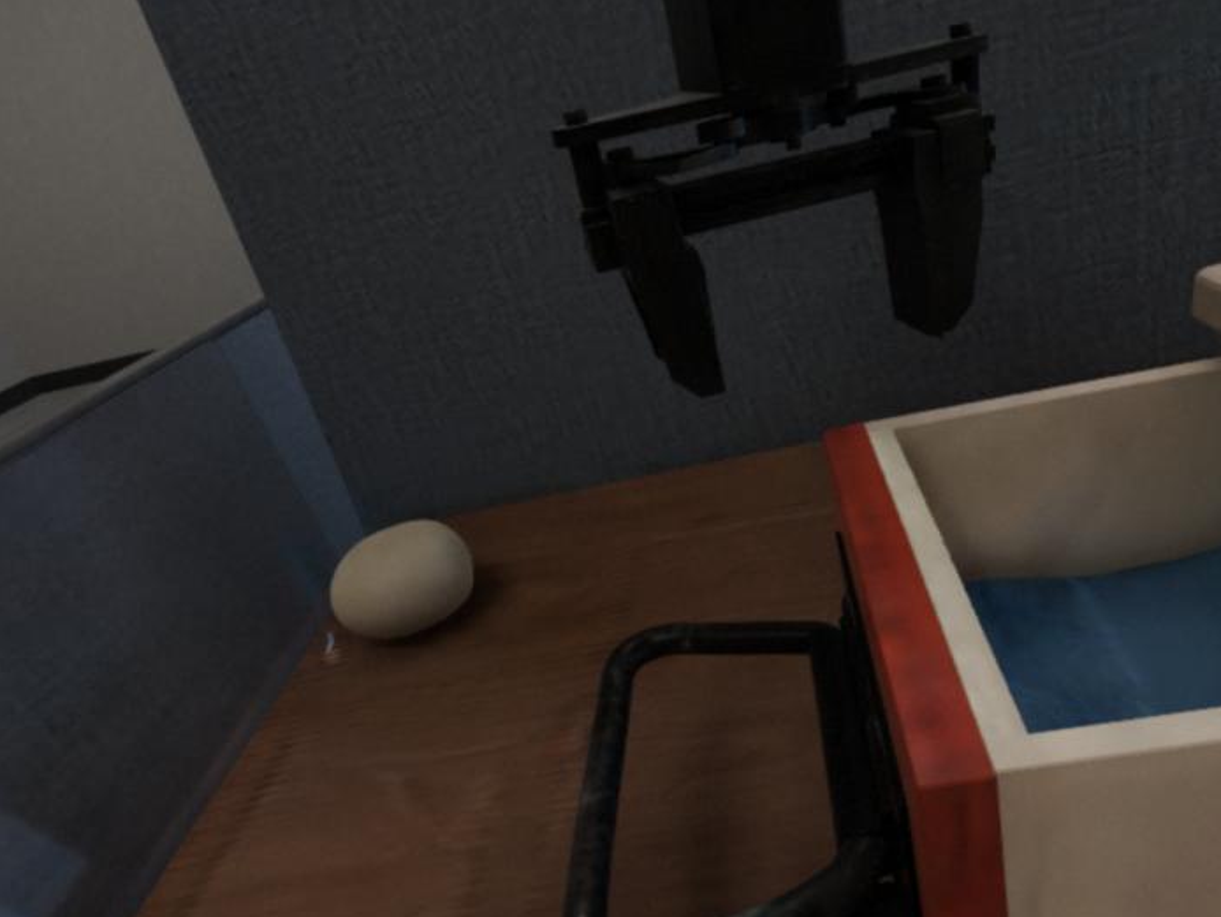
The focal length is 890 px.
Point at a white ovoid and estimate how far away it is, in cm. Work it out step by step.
Pixel: (393, 583)
Edges: (334, 613), (466, 547)
Apparent size = √((466 − 334)² + (613 − 547)²) = 148 px
Actual size ≈ 5.2 cm
Distance = focal length × actual size ÷ apparent size = 890 × 5.2 ÷ 148 = 31.3 cm
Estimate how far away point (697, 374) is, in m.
0.209
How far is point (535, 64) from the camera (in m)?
0.348
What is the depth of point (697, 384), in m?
0.209
